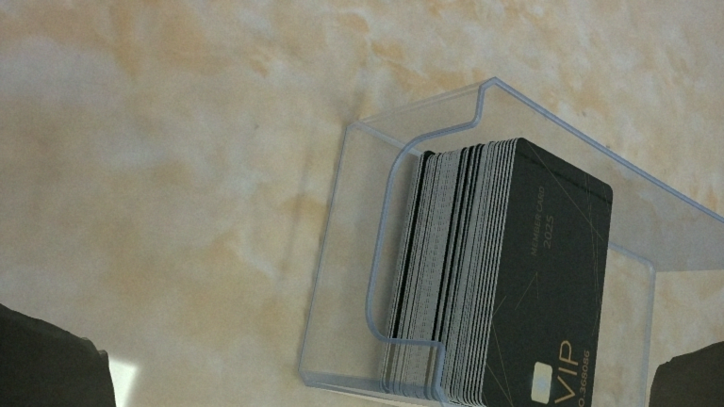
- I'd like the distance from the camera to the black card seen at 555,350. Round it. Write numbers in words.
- Ten inches
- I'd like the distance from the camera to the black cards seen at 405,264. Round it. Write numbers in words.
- Eleven inches
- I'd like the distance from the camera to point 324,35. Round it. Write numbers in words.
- Eleven inches
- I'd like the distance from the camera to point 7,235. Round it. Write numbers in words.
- Eight inches
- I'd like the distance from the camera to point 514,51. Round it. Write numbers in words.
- Fourteen inches
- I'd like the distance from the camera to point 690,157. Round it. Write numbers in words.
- Seventeen inches
